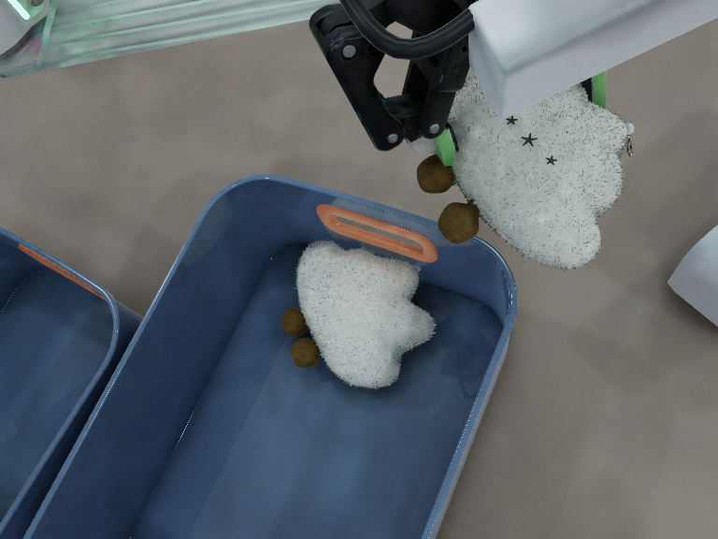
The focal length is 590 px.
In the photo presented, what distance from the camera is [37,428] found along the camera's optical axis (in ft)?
1.438

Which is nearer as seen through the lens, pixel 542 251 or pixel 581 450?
pixel 542 251

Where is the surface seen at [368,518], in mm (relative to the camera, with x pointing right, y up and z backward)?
(6, -151, -356)

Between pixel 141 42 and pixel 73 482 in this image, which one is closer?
pixel 73 482

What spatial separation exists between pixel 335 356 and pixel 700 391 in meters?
0.217

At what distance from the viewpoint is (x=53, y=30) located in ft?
2.800

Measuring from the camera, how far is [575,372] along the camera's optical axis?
366 millimetres

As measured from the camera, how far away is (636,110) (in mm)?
418

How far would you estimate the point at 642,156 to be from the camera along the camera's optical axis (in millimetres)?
405

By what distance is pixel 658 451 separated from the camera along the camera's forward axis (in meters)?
0.340

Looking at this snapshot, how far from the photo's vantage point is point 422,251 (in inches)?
14.18

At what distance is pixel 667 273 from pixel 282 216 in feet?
0.834

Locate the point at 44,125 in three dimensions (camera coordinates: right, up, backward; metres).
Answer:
(-0.308, 0.140, -0.573)

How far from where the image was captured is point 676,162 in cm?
39.7

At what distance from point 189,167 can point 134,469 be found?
25.3cm

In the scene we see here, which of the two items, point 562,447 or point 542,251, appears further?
point 562,447

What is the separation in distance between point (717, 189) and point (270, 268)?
0.310 meters
